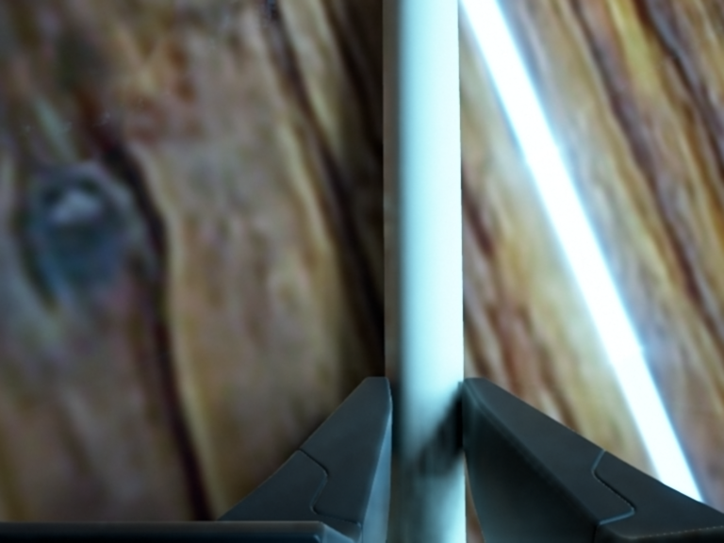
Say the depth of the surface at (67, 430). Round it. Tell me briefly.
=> About 0.11 m from the camera.
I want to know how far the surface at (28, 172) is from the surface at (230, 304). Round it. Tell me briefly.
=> About 0.04 m, straight-line.
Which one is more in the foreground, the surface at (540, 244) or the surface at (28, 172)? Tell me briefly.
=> The surface at (28, 172).
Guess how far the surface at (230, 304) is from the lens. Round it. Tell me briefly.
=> 0.12 m or so.
